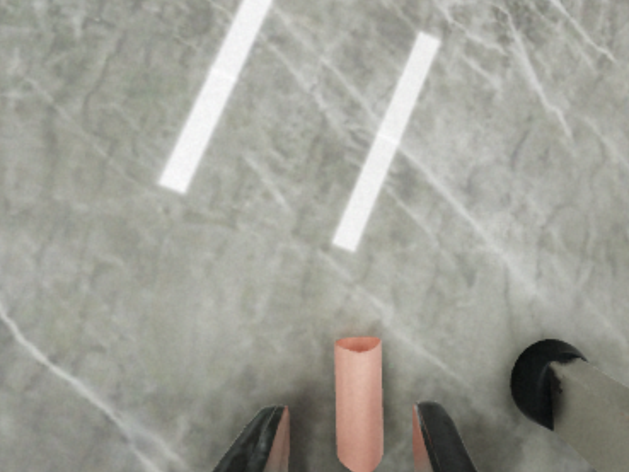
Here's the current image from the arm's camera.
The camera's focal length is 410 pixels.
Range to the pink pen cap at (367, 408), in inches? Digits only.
4.3
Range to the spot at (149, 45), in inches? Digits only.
4.3
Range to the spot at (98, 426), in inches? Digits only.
4.7
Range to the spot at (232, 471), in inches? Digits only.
3.0
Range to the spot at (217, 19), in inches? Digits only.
4.3
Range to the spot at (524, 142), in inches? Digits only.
4.6
